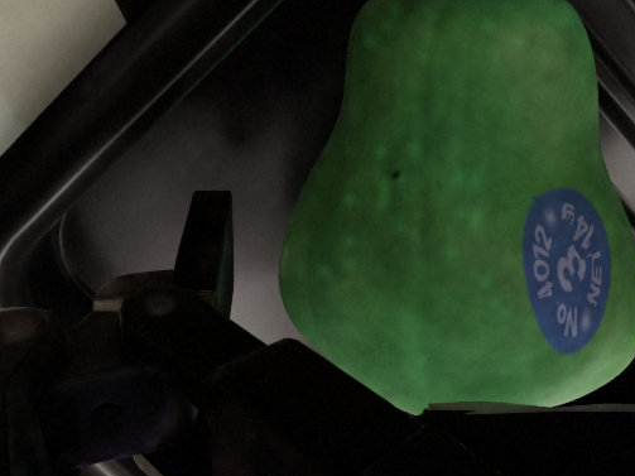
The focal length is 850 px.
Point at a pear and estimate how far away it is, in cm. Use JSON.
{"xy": [479, 163], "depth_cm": 13.5}
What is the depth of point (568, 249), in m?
0.137
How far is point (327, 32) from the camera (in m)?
0.179
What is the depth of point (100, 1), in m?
0.179
